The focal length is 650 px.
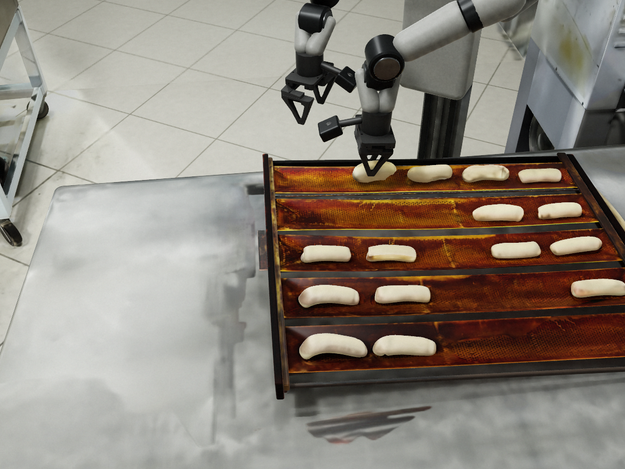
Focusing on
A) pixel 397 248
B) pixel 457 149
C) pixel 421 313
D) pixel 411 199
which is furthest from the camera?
pixel 457 149

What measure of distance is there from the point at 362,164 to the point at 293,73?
23.5cm

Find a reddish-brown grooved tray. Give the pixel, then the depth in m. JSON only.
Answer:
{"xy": [494, 348], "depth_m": 1.036}

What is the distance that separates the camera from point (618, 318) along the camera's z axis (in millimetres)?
1087

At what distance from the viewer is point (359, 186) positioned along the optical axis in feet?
4.35

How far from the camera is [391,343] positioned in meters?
1.01

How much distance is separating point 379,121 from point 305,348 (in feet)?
1.51

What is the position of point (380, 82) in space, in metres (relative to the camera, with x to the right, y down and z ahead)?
(0.125, -0.277, 1.185)

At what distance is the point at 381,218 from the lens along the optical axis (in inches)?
49.68

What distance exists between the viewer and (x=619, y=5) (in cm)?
149.9

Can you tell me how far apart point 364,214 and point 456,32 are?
37.5cm

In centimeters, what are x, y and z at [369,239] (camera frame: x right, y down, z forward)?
(10.5, 0.9, 120.7)

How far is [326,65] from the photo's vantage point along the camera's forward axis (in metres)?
1.31

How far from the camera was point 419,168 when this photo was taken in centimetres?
132.8

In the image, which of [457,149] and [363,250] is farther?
[457,149]

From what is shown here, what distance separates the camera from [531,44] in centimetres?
200.1

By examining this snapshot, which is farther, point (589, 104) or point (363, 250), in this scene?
point (589, 104)

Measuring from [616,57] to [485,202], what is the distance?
611mm
